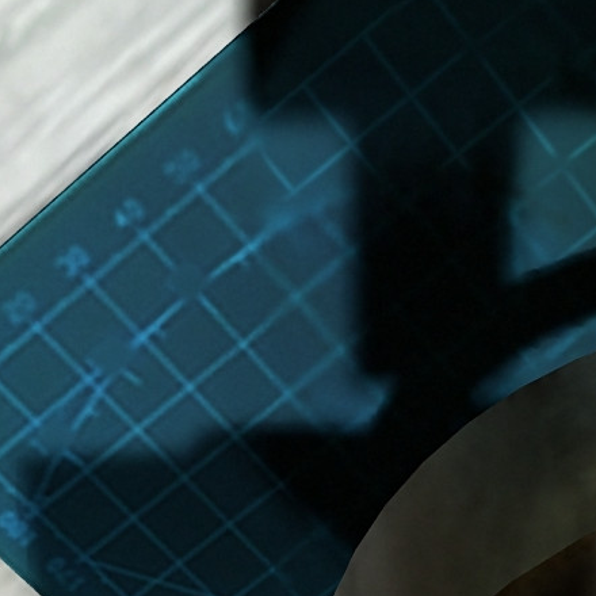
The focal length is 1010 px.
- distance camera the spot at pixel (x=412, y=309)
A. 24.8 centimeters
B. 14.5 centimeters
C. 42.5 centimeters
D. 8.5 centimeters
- B
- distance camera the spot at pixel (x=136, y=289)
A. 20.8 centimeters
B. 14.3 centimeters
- B
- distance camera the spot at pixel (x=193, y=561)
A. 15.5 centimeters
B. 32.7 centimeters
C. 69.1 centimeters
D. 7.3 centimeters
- A
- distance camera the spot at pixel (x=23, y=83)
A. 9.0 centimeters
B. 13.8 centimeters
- B
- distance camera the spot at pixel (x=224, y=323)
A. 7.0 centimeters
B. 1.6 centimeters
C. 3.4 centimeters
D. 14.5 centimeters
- D
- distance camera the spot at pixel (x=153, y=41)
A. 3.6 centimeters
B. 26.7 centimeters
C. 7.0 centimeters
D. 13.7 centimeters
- D
